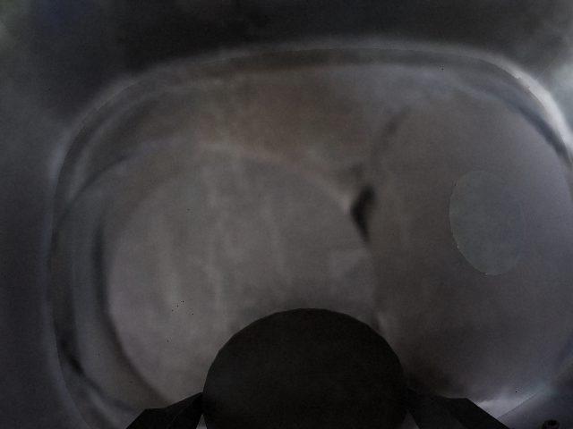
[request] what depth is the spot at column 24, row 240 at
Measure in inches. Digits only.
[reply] 5.2
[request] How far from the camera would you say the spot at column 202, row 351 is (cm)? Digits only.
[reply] 14.8
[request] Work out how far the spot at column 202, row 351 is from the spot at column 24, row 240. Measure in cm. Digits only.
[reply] 14.5
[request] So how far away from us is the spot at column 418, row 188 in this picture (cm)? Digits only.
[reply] 17.5
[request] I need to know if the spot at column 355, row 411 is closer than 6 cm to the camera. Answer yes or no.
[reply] No.
